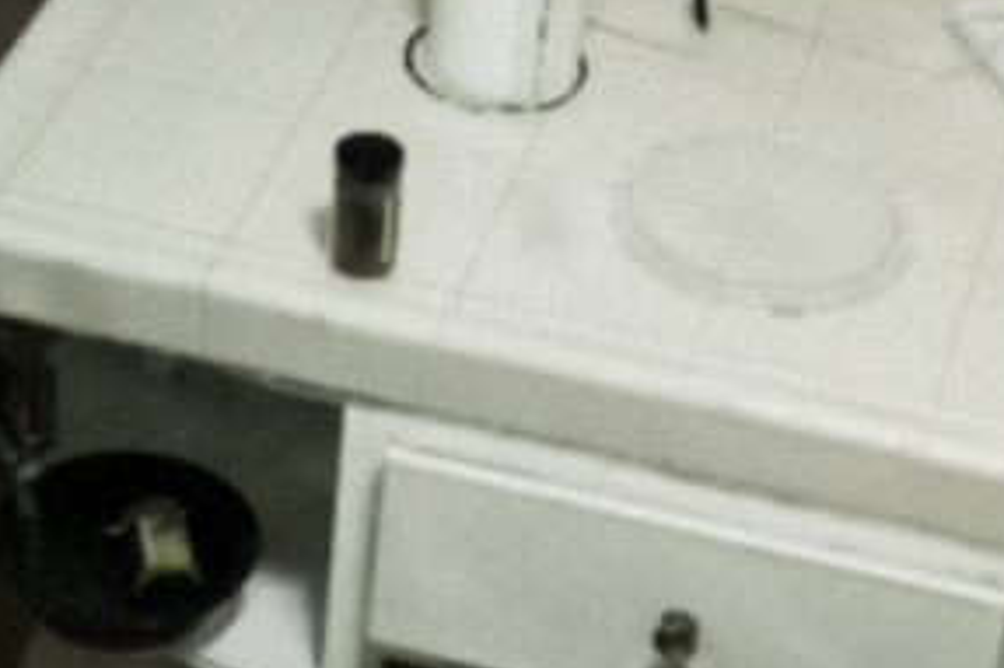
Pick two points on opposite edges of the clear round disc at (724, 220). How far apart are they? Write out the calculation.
Physical span ≈ 20.1 cm
Opposite edges: (612, 220), (912, 220)
Span in pixels = 912 − 612 = 300 px
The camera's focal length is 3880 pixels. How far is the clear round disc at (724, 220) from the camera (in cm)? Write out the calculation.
Distance from the camera = focal length × physical span / span in pixels = 3880 × 20.1 / 300 = 260.0 cm
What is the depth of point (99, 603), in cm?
263.5
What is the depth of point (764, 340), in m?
2.461
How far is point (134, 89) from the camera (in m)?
2.605
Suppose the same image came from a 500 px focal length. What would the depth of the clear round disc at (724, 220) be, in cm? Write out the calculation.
Distance from the camera = focal length × physical span / span in pixels = 500 × 20.1 / 300 = 33.5 cm
